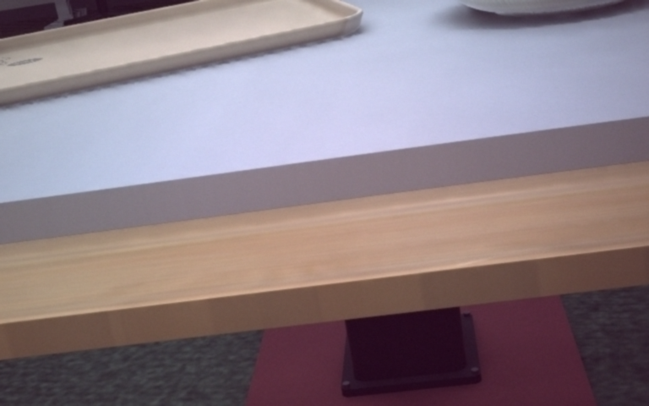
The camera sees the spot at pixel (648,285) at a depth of 168.2 cm.
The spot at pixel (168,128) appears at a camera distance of 61.5 cm.
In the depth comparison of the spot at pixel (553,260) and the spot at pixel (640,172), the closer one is the spot at pixel (553,260).
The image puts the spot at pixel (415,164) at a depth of 50.6 cm.
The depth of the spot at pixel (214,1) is 102.5 cm.
